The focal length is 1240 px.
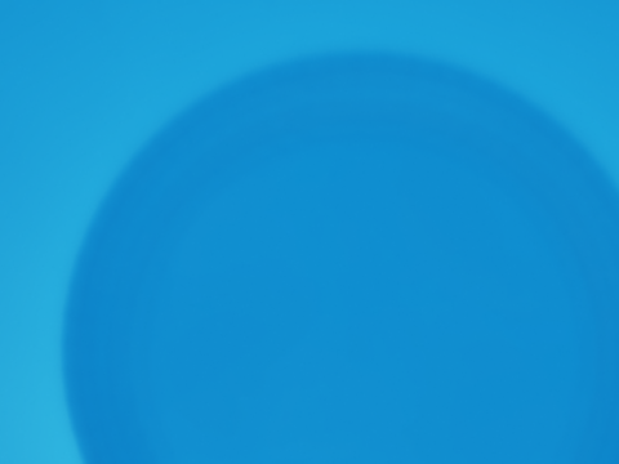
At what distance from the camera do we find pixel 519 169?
0.234 metres

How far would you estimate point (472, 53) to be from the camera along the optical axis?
220 mm

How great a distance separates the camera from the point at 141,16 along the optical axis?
18.3 cm

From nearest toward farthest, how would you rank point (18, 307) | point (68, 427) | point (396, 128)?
point (18, 307) → point (68, 427) → point (396, 128)

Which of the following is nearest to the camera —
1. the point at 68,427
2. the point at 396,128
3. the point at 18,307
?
the point at 18,307

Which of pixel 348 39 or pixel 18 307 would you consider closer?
pixel 18 307

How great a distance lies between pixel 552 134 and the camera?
9.00 inches

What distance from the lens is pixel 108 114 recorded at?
202 millimetres

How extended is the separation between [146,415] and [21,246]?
5.1cm

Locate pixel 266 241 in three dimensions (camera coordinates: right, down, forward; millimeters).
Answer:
(-8, 2, 233)

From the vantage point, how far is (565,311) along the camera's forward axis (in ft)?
0.751

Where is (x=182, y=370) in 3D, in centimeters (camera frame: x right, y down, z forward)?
(-2.3, 2.6, 22.8)

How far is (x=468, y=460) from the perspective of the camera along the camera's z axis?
223 mm

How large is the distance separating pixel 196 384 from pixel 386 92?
6.6 centimetres

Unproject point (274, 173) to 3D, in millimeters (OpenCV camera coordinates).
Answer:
(-7, -11, 236)

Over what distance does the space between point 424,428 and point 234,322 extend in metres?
0.040

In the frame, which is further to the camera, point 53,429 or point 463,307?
point 463,307

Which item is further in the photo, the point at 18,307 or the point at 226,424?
the point at 226,424

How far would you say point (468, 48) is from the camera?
0.716 feet

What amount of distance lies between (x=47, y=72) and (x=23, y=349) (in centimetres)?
4.6

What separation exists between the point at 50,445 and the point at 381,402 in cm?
6.3

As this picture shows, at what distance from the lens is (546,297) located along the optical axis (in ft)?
0.753

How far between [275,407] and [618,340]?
64 mm
